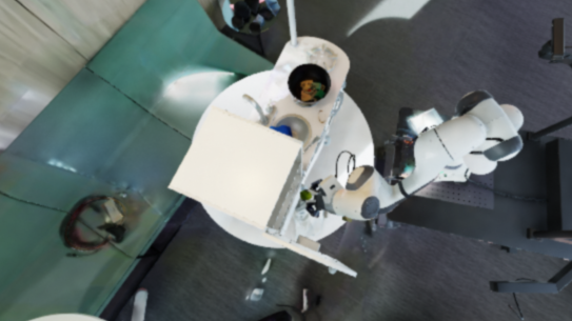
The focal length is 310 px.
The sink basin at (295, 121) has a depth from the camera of 131 cm.
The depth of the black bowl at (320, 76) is 127 cm.
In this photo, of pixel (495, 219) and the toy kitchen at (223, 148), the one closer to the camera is the toy kitchen at (223, 148).
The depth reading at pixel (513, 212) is 147 cm.
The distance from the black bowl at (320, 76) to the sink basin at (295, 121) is 21 cm.
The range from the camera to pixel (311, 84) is 125 cm.
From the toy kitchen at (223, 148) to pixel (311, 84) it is 54 cm.
